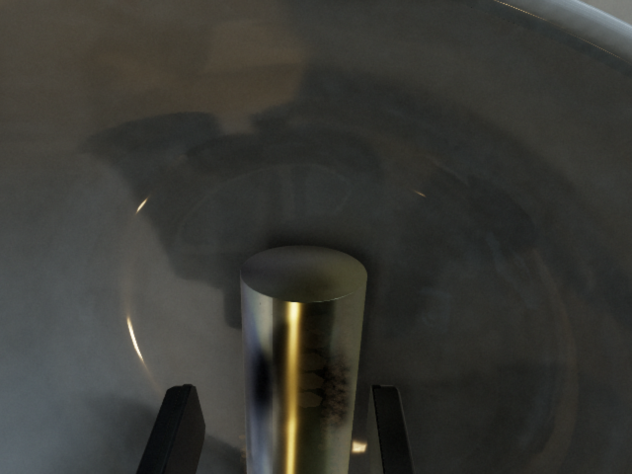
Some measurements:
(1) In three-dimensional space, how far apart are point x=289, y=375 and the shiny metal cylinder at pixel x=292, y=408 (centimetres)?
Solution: About 1.0 cm
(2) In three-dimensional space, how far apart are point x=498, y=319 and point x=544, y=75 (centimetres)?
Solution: About 8.3 cm
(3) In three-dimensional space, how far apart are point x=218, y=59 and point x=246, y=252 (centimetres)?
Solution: About 5.9 cm
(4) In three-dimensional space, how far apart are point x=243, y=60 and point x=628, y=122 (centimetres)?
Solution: About 5.9 cm
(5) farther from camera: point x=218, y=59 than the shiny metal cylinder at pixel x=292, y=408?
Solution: Nope
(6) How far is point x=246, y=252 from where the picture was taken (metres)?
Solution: About 0.115 m
